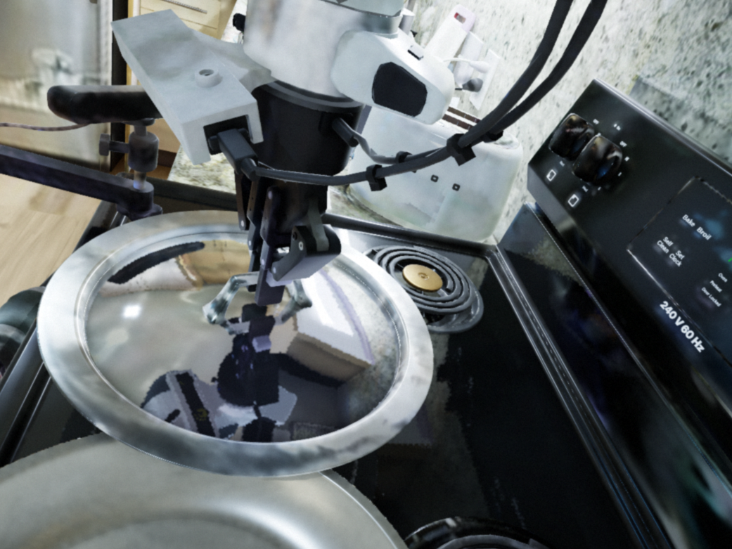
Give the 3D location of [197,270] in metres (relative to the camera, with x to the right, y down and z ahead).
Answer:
(-0.144, -0.003, 0.462)

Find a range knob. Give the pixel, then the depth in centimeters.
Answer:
[567, 139], 67.8 centimeters

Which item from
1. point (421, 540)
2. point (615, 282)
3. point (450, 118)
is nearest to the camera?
point (421, 540)

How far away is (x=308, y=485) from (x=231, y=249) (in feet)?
0.778

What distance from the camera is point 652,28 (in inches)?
27.87

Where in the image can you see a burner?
[424,274]

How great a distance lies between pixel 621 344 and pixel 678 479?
0.151 meters

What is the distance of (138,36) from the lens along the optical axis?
0.303 metres

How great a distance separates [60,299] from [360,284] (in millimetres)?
257

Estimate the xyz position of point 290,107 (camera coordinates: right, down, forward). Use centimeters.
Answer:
(-4.4, -9.6, 31.3)

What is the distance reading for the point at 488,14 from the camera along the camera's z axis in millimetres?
1265

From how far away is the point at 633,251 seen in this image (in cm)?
54.6

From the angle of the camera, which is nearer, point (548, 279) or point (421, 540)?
point (421, 540)

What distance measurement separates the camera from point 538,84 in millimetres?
984

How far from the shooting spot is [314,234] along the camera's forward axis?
13.69 inches

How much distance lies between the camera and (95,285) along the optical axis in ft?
1.409

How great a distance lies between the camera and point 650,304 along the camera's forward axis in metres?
0.506

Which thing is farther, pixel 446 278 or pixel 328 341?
pixel 446 278

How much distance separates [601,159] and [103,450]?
22.91 inches

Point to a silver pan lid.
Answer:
(138, 301)
